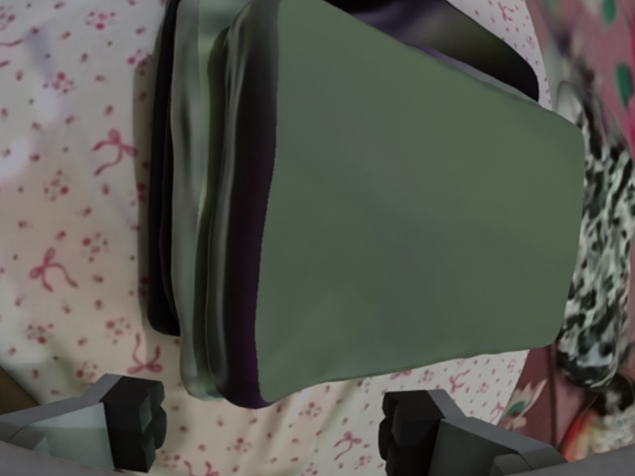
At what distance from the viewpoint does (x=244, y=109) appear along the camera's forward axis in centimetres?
14.8

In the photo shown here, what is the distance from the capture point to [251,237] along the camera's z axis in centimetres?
14.7

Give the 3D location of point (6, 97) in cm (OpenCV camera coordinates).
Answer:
(-18.3, -8.5, 17.8)

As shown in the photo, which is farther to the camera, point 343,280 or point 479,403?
point 479,403

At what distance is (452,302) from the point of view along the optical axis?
0.653 ft

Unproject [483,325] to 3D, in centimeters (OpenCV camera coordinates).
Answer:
(9.6, 5.0, 21.5)

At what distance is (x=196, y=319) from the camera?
0.18 meters

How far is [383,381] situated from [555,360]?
457 millimetres

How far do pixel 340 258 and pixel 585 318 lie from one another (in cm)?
64.0

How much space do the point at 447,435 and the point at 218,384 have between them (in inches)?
4.79

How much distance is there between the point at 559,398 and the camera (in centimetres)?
63.0

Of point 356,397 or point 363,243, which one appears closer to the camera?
point 363,243

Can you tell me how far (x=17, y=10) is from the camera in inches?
6.77

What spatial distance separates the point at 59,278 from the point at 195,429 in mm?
139

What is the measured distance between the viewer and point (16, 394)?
18.7cm

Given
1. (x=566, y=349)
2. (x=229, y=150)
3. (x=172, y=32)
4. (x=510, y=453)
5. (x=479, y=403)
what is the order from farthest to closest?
(x=566, y=349)
(x=479, y=403)
(x=172, y=32)
(x=229, y=150)
(x=510, y=453)

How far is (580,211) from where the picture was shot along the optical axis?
0.819 ft
